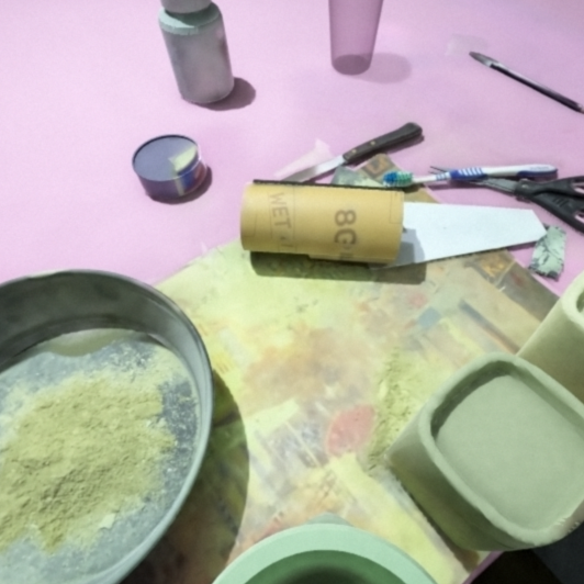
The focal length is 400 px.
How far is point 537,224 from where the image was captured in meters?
0.369

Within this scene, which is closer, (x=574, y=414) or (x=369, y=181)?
(x=574, y=414)

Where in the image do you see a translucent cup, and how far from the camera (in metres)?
(356, 49), 0.491 metres

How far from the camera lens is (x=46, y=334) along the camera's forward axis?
1.096 feet

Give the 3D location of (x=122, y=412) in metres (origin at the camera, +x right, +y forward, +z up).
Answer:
(-0.122, 0.291, -0.088)

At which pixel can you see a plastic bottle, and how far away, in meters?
(202, 62), 0.459 meters

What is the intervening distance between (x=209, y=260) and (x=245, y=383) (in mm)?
124

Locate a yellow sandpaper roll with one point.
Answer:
(348, 229)

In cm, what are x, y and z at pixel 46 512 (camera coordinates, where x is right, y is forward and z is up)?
(-15.8, 25.9, -14.3)

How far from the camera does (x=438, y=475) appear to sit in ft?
0.610

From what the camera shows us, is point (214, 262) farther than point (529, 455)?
Yes

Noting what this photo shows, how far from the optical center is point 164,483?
26.7 centimetres

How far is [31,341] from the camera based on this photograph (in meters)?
0.331

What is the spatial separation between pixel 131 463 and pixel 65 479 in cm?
4.1

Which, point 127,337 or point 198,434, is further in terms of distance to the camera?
point 127,337

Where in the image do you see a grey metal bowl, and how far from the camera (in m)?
[33,518], 0.258 m

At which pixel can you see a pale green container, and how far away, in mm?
[497, 425], 198 mm

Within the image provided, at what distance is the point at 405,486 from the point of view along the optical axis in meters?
0.255

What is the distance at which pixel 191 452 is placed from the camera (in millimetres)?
276

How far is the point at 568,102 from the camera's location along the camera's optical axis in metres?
0.467

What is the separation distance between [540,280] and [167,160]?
0.372m

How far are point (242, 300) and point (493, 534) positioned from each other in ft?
0.796
